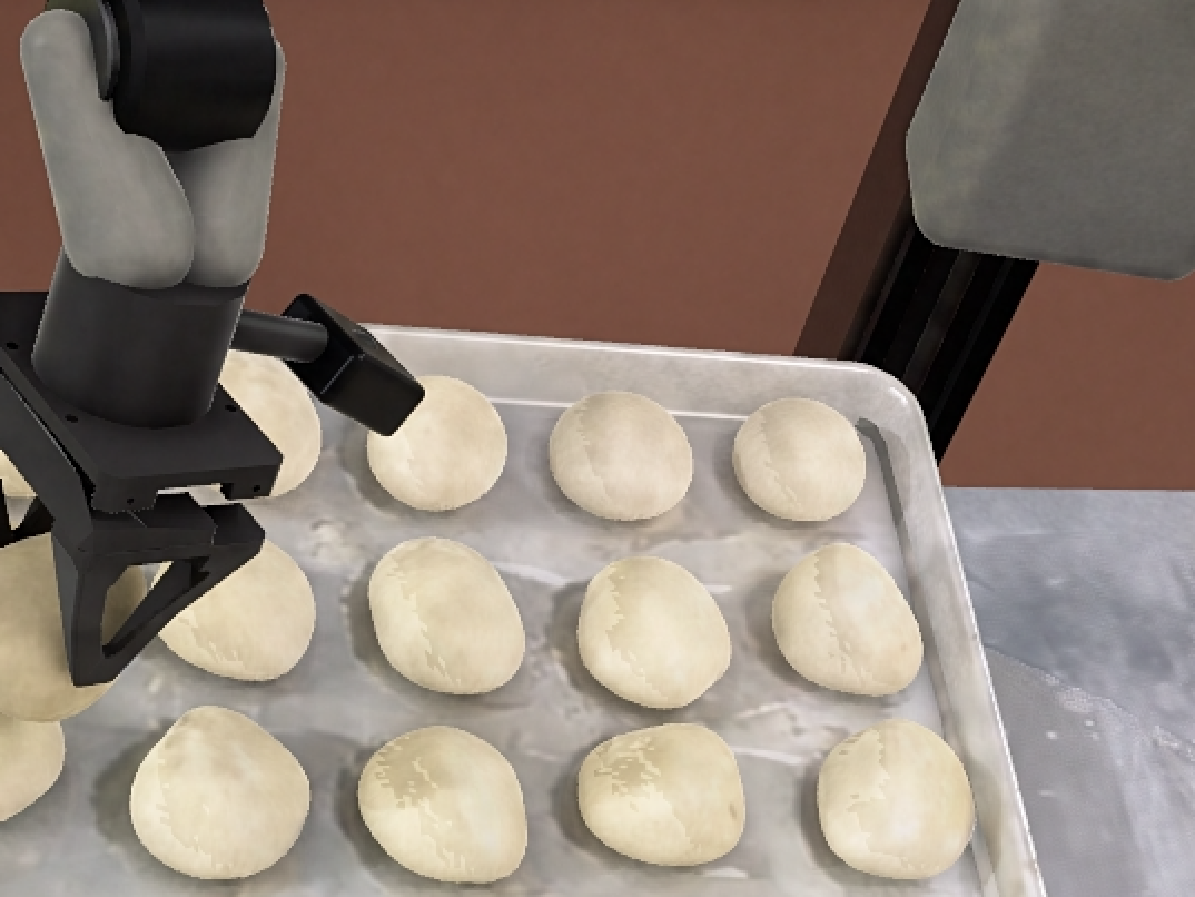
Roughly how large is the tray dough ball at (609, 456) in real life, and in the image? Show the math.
Actual size ≈ 6.3 cm
Edges: (550, 456), (692, 456)
Size in the image = 692 − 550 = 142 px
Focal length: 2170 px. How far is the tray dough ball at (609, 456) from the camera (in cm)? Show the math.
Distance from the camera = focal length × actual size / size in the image = 2170 × 6.3 / 142 = 96.3 cm
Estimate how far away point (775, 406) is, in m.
0.984
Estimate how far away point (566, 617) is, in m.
0.923
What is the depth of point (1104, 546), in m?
1.066
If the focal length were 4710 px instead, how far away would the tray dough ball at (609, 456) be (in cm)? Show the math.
Distance from the camera = focal length × actual size / size in the image = 4710 × 6.3 / 142 = 209.0 cm
